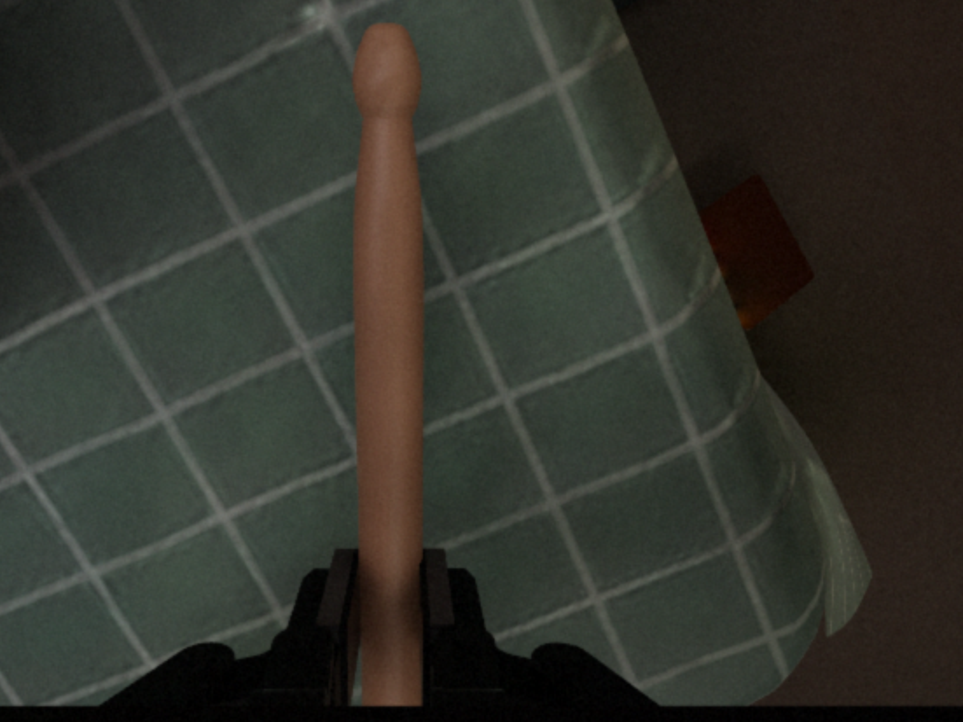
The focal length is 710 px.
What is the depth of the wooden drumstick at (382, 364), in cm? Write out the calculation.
True size ≈ 1.5 cm
Endpoints: (354, 364), (422, 364)
Size in pixels = 422 − 354 = 68 px
Distance from the camera = focal length × true size ÷ size in pixels = 710 × 1.5 ÷ 68 = 15.7 cm
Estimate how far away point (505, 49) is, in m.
0.191
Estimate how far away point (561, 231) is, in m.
0.204
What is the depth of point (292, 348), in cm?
21.1
